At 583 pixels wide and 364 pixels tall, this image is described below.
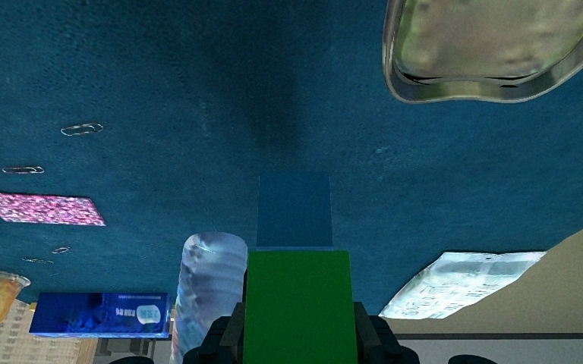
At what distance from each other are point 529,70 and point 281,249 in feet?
0.339

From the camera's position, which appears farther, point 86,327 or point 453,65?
point 86,327

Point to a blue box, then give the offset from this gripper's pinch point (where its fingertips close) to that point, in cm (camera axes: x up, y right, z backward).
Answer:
(148,321), offset (-14.3, -20.4, -44.5)

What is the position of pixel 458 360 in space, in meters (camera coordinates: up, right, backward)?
(-0.044, 0.041, -0.103)

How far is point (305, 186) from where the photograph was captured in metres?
0.179

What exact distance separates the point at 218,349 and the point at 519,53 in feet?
0.355

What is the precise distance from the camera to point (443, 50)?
10.5cm

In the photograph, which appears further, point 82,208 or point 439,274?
point 439,274

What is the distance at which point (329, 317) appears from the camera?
0.384ft

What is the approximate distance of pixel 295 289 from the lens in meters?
0.121

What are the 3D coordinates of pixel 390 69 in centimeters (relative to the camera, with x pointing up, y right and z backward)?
(2.9, 2.5, -10.6)

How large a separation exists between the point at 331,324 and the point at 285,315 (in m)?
0.013

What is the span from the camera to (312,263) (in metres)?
0.125

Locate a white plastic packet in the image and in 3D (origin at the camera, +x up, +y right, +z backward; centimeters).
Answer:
(464,280), at (-12.0, 21.0, -51.0)

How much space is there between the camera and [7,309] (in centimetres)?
53.0

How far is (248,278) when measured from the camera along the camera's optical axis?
0.123 m

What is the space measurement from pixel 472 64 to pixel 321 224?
8.5 cm

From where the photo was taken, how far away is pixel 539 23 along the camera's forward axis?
0.098 m
